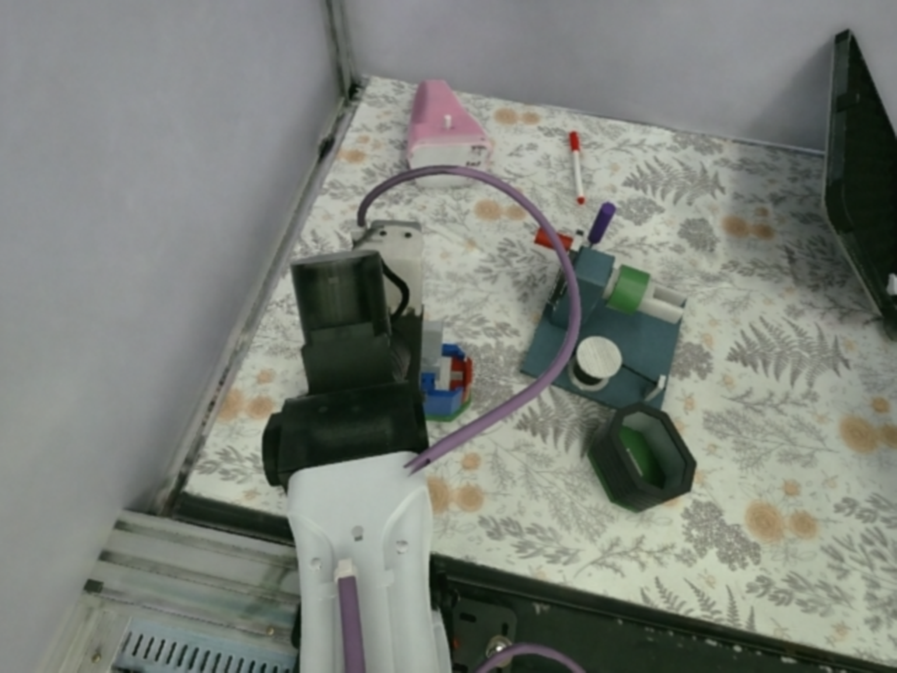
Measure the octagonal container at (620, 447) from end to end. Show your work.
True span ≈ 10.0 cm
Opposite edges: (598, 478), (680, 437)
Span in pixels = √((680 - 598)² + (478 - 437)²) = 92 px
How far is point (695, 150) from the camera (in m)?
0.804
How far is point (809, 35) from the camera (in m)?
0.690
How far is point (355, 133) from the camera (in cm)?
79.1
